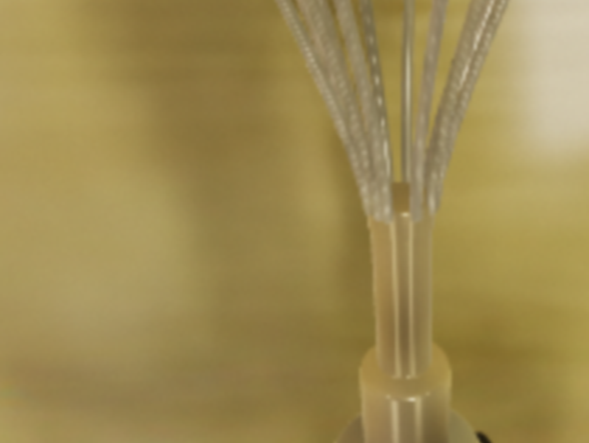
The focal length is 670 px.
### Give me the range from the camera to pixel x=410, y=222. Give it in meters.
About 0.062 meters.

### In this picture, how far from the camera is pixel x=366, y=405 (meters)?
About 0.075 meters.

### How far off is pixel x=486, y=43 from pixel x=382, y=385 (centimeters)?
About 3.8 centimeters.

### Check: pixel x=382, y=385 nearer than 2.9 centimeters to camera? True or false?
False.

